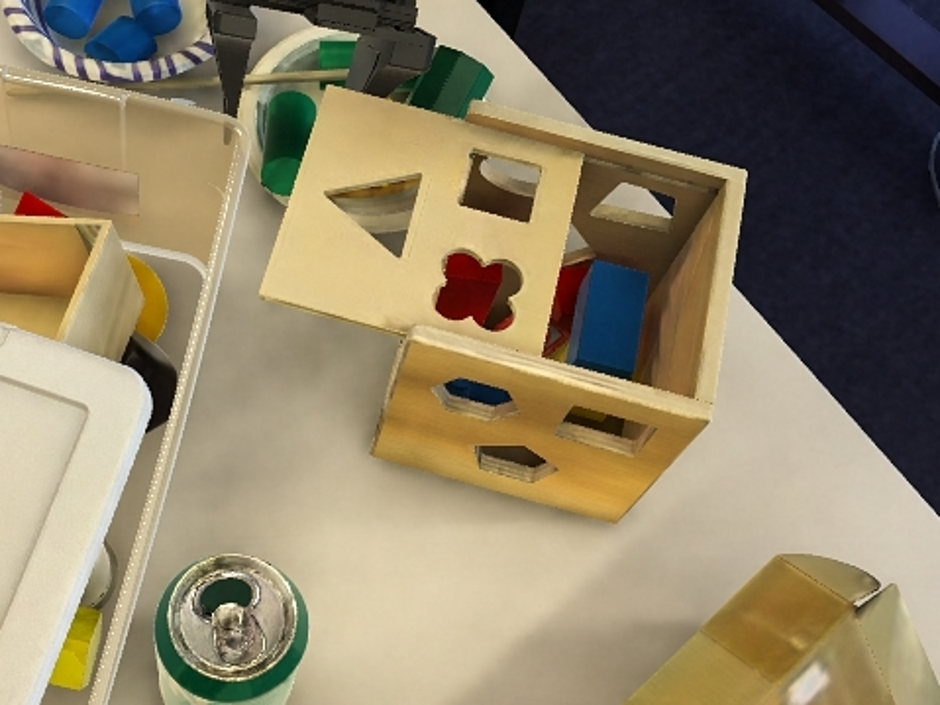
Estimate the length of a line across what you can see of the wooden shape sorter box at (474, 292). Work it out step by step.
Real size ≈ 20.6 cm
Edges: (276, 240), (720, 357)
Size in pixels = √((720 - 276)² + (357 - 240)²) = 459 px
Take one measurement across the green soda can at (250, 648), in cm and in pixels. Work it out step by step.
Real size ≈ 6.3 cm
Edges: (155, 648), (306, 648)
Size in pixels = 306 - 155 = 151 px
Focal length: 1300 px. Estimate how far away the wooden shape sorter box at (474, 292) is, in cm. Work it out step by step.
Depth = focal length × real size / size in pixels = 1300 × 20.6 / 459 = 58.3 cm
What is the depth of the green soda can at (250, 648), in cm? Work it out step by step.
Depth = focal length × real size / size in pixels = 1300 × 6.3 / 151 = 54.2 cm
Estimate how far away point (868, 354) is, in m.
1.612
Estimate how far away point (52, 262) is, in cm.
66.4
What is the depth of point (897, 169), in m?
1.736
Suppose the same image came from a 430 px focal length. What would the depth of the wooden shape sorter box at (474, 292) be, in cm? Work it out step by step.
Depth = focal length × real size / size in pixels = 430 × 20.6 / 459 = 19.3 cm
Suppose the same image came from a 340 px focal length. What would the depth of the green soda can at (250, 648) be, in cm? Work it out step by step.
Depth = focal length × real size / size in pixels = 340 × 6.3 / 151 = 14.2 cm
